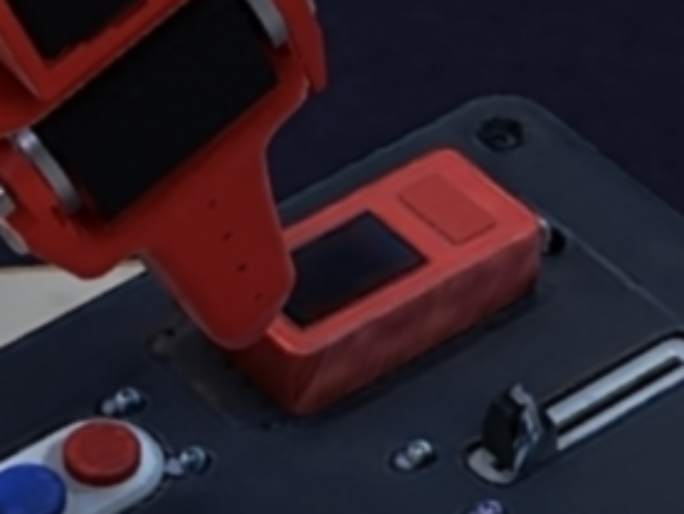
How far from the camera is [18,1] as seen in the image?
1.868ft

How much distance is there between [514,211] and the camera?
0.739m

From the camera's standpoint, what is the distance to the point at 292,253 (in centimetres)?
73.1

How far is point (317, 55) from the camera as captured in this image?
24.39 inches

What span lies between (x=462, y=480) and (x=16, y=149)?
0.138m

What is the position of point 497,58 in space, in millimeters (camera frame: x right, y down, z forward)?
(66, -85, 2043)

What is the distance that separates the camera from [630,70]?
2.038 m

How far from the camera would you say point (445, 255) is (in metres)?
0.731

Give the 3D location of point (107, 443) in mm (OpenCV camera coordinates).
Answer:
(-35, 28, 714)

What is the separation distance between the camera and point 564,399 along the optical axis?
729 mm

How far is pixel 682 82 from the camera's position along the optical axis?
80.01 inches

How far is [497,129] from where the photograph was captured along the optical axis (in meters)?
0.777

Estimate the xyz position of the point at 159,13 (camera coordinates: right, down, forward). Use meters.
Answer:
(-0.023, -0.030, 0.594)
